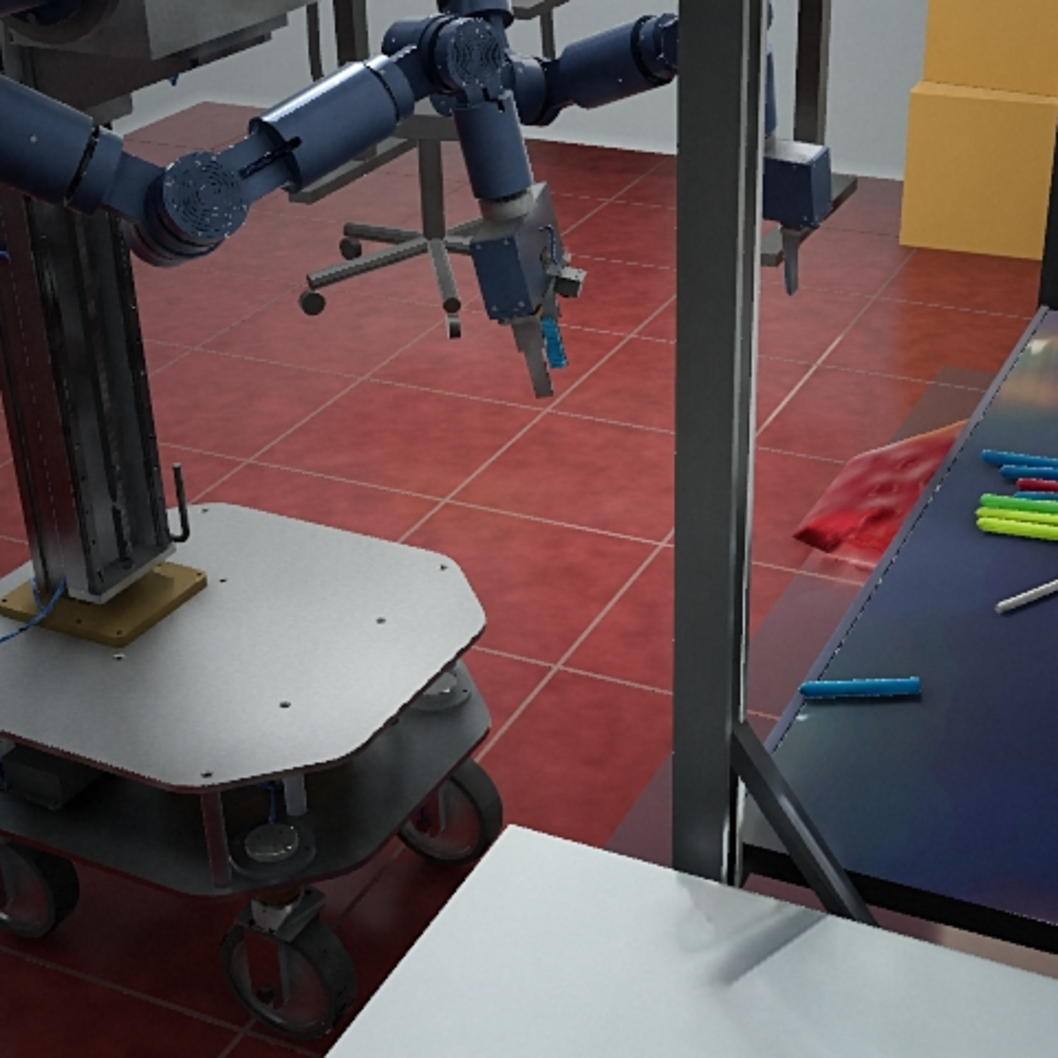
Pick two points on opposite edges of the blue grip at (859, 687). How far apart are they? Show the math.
True size ≈ 9.7 cm
Edge pixels: (798, 690), (921, 685)
Size in pixels = √((921 - 798)² + (690 - 685)²) = 123 px
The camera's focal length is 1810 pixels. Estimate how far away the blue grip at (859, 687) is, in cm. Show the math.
Depth = focal length × true size / size in pixels = 1810 × 9.7 / 123 = 142.7 cm
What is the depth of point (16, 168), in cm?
147.0
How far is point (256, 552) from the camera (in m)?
2.268
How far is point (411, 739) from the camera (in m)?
2.150
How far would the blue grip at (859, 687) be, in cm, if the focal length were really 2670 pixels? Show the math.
Depth = focal length × true size / size in pixels = 2670 × 9.7 / 123 = 210.6 cm
